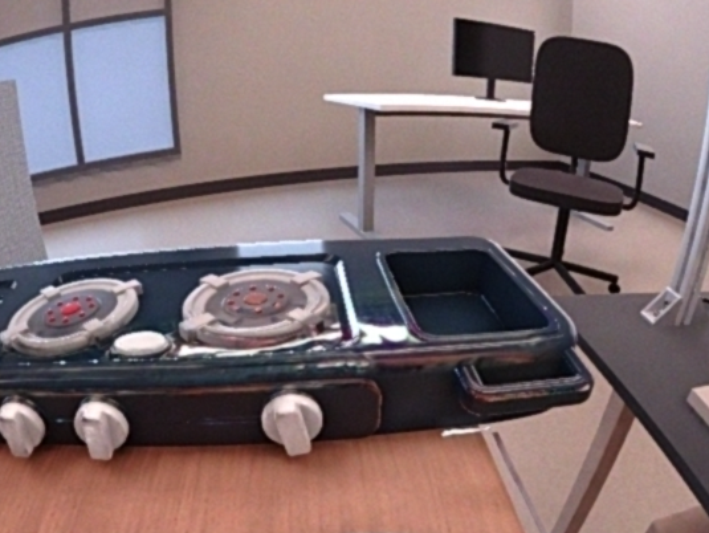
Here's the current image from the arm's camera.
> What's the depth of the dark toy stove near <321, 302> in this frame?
From where the picture was taken, the dark toy stove near <321, 302> is about 25.1 centimeters away.
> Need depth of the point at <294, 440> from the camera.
The distance between the lens and the point at <294, 440> is 19.7 centimeters.
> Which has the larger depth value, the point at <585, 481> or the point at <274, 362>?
In this photo, of the point at <585, 481> and the point at <274, 362>, the more distant one is the point at <585, 481>.
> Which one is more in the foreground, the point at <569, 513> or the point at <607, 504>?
In this photo, of the point at <569, 513> and the point at <607, 504>, the one closer to the camera is the point at <569, 513>.
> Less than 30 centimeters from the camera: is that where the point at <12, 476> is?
Yes.
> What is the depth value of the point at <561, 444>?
In this image, the depth of the point at <561, 444> is roughly 115.5 centimeters.
